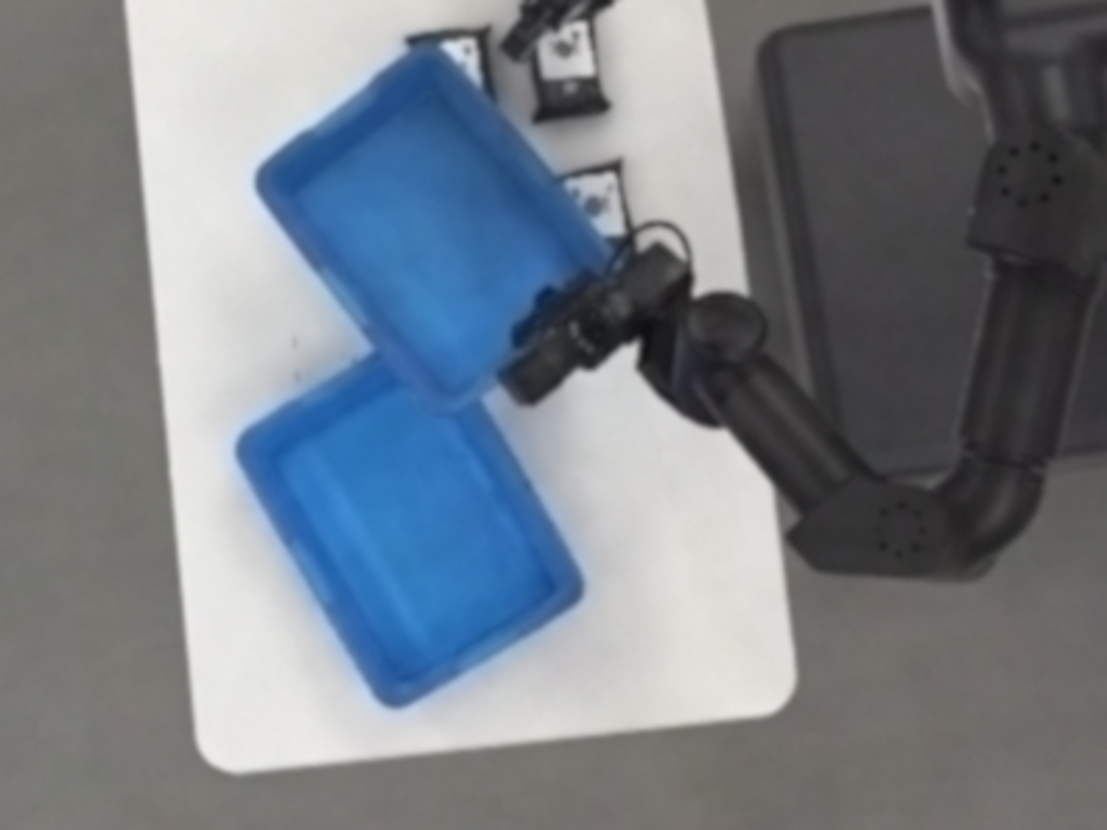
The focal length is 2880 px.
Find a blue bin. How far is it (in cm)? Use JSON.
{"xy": [440, 292], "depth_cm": 287.7}
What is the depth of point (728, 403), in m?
2.461
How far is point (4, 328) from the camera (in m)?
3.828
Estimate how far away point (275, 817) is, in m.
3.617
